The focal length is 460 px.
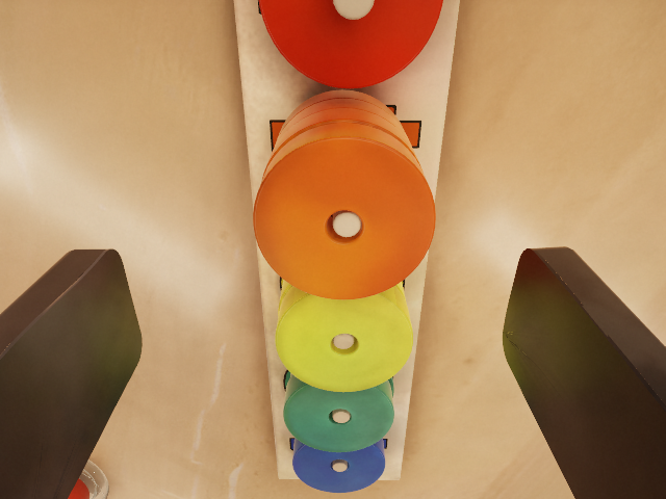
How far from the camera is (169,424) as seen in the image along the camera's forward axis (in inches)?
7.96

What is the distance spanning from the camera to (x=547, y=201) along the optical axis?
0.482ft

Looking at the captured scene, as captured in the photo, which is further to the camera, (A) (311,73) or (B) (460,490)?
(B) (460,490)

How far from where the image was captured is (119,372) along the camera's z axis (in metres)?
0.069

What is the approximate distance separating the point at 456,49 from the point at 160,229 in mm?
106

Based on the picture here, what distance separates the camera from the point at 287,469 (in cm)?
19.9

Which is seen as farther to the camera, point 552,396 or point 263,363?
point 263,363

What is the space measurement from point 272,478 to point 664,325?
0.592 feet

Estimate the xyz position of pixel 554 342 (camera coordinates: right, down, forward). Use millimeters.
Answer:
(30, 12, 62)

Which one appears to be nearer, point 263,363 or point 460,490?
point 263,363

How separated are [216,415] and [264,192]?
14.3 cm

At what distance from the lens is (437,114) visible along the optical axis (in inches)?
4.81

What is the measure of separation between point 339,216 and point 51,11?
0.322 feet

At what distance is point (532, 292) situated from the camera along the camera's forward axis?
0.067m

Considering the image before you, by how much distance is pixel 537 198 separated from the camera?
0.146m

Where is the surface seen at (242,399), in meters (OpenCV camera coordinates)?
(-0.038, 0.063, 0.194)

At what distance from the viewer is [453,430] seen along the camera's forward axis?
0.666 feet

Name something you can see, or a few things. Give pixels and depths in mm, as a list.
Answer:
- orange disc (370,260): 96 mm
